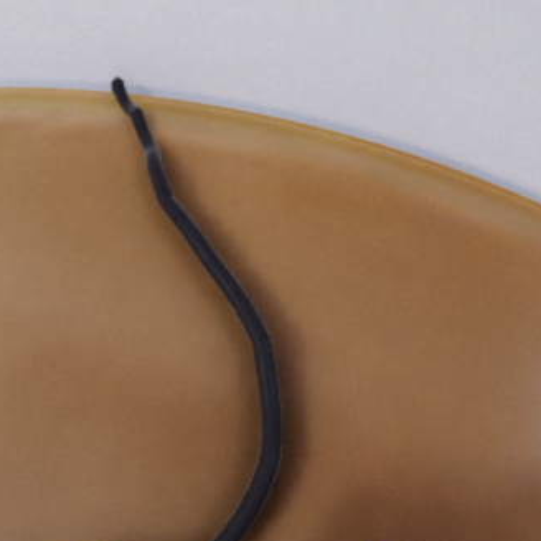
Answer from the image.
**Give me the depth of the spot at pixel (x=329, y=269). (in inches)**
7.1

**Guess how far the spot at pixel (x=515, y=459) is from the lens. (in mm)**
141

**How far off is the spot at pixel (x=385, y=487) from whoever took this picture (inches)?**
5.3

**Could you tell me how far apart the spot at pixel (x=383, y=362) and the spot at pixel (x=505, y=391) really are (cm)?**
4.5

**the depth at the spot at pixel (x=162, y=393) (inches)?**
5.9

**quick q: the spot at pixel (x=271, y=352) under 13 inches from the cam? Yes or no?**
yes

